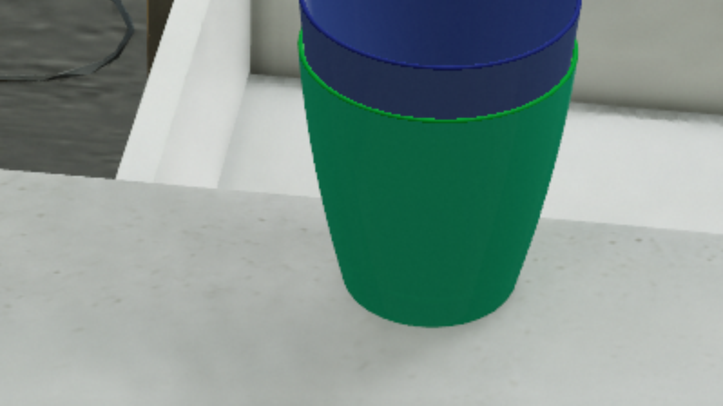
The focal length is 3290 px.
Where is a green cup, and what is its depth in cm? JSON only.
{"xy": [437, 202], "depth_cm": 89.3}
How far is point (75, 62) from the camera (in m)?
2.646
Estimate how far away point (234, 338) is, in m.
0.923
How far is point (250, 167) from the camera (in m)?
1.276
